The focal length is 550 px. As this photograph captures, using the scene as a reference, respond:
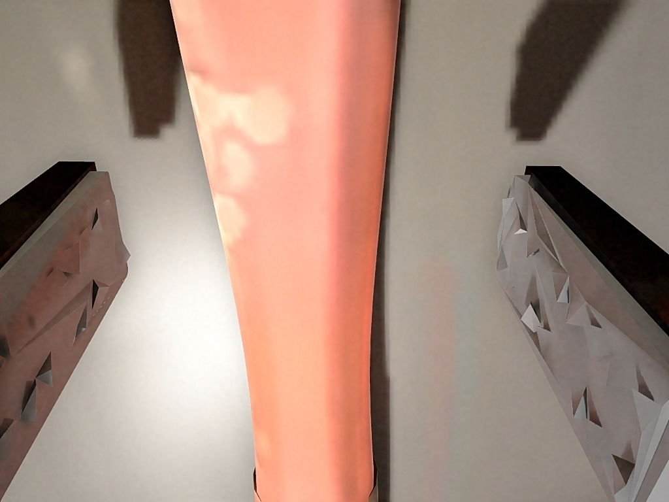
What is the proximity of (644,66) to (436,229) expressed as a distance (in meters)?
0.04

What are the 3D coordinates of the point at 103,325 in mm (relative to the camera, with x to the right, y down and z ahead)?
(-43, 14, 102)

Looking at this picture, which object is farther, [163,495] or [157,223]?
[163,495]

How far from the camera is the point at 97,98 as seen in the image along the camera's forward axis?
0.266ft

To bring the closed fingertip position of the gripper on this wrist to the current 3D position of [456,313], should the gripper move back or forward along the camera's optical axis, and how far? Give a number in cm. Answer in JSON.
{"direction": "forward", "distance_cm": 3.0}

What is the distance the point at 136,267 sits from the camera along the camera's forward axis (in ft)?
0.31

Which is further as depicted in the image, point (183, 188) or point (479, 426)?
point (479, 426)

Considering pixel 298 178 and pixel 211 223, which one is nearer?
pixel 298 178

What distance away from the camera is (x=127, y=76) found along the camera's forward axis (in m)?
0.08

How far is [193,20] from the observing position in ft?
0.19

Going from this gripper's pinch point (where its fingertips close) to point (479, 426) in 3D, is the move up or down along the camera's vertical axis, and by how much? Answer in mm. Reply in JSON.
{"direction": "down", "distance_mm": 41}

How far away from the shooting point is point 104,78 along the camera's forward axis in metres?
0.08

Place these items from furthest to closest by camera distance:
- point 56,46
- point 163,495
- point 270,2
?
point 163,495 > point 56,46 > point 270,2

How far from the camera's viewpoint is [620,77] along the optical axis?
81mm

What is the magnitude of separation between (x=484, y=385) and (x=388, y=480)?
34 millimetres

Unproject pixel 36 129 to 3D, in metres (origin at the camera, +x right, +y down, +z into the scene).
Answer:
(-0.045, -0.018, 0.083)

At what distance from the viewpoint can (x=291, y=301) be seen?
7.6 centimetres

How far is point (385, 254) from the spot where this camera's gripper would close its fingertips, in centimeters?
2.7

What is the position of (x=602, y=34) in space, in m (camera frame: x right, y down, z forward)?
(0.038, -0.031, 0.078)

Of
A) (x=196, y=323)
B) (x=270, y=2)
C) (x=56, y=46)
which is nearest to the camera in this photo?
(x=270, y=2)

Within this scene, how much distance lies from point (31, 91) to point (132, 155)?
16 mm

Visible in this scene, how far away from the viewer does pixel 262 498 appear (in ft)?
0.32

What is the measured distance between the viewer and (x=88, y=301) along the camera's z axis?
60mm

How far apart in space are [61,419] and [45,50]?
7.4 cm

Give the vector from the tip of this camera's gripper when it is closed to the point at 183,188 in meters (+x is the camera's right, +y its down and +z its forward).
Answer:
(-0.021, -0.006, 0.016)

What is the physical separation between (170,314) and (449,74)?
63 mm

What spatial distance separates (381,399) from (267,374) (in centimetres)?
3.8
